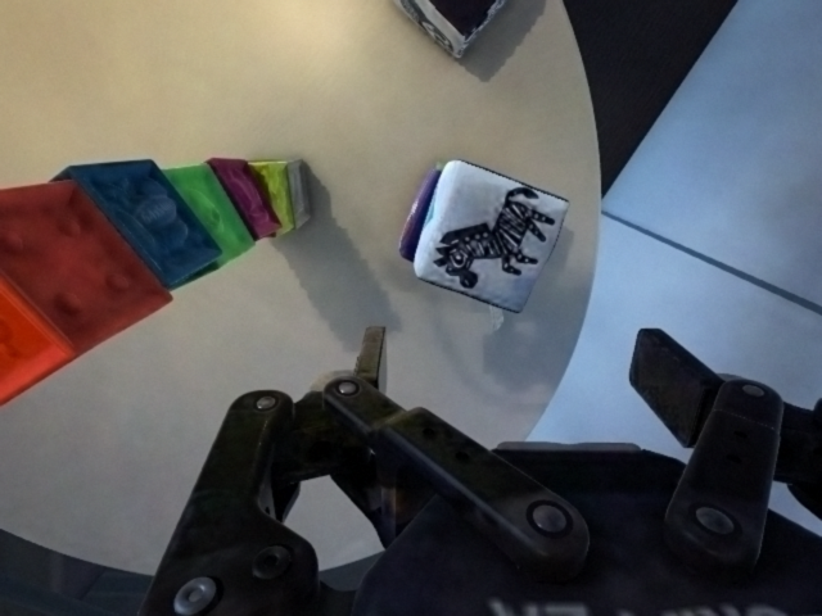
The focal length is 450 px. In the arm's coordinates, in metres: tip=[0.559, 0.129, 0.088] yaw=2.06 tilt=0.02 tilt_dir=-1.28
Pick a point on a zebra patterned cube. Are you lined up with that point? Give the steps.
Zebra patterned cube: at (470, 212)
Going straight down, the gripper lands at: (470, 253)
Error right in the picture ≈ -0.001 m
Error up in the picture ≈ 0.026 m
Picture right, in the arm's axes = (cos(yaw), sin(yaw)) = (cos(2.06), sin(2.06)) = (-0.470, 0.883)
Picture up, in the arm's axes = (-sin(yaw), cos(yaw)) = (-0.883, -0.470)
Move = error right × picture right + error up × picture up = -0.001 × (-0.470, 0.883) + 0.026 × (-0.883, -0.470) = (-0.022, -0.013) m
Goal = tip + move = (0.559, 0.129) + (-0.022, -0.013) = (0.537, 0.116) m
Length of the move = √((-0.022)² + (-0.013)²) = 0.026 m
Lined up (within 0.02 m)? 0.026 ≥ 0.02, so no
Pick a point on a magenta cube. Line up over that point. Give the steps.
Magenta cube: at (247, 185)
Going straight down, the gripper lands at: (470, 253)
Error right in the picture ≈ -0.150 m
Error up in the picture ≈ 0.036 m
Picture right, in the arm's axes = (cos(yaw), sin(yaw)) = (cos(2.06), sin(2.06)) = (-0.470, 0.883)
Picture up, in the arm's axes = (-sin(yaw), cos(yaw)) = (-0.883, -0.470)
Move = error right × picture right + error up × picture up = -0.150 × (-0.470, 0.883) + 0.036 × (-0.883, -0.470) = (0.039, -0.149) m
Goal = tip + move = (0.559, 0.129) + (0.039, -0.149) = (0.598, -0.020) m
Length of the move = √(0.039² + (-0.149)²) = 0.154 m
Lined up already (within 0.02 m)? 0.154 ≥ 0.02, so no
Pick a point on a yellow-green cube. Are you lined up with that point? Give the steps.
Yellow-green cube: at (274, 191)
Going straight down, the gripper lands at: (470, 253)
Error right in the picture ≈ -0.144 m
Error up in the picture ≈ 0.027 m
Picture right, in the arm's axes = (cos(yaw), sin(yaw)) = (cos(2.06), sin(2.06)) = (-0.470, 0.883)
Picture up, in the arm's axes = (-sin(yaw), cos(yaw)) = (-0.883, -0.470)
Move = error right × picture right + error up × picture up = -0.144 × (-0.470, 0.883) + 0.027 × (-0.883, -0.470) = (0.044, -0.140) m
Goal = tip + move = (0.559, 0.129) + (0.044, -0.140) = (0.603, -0.011) m
Length of the move = √(0.044² + (-0.140)²) = 0.147 m
Lined up (within 0.02 m)? 0.147 ≥ 0.02, so no
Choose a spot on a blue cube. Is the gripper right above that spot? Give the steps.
Blue cube: at (153, 217)
Going straight down, the gripper lands at: (470, 253)
Error right in the picture ≈ -0.147 m
Error up in the picture ≈ 0.036 m
Picture right, in the arm's axes = (cos(yaw), sin(yaw)) = (cos(2.06), sin(2.06)) = (-0.470, 0.883)
Picture up, in the arm's axes = (-sin(yaw), cos(yaw)) = (-0.883, -0.470)
Move = error right × picture right + error up × picture up = -0.147 × (-0.470, 0.883) + 0.036 × (-0.883, -0.470) = (0.037, -0.147) m
Goal = tip + move = (0.559, 0.129) + (0.037, -0.147) = (0.596, -0.018) m
Length of the move = √(0.037² + (-0.147)²) = 0.152 m
Lined up (within 0.02 m)? 0.152 ≥ 0.02, so no
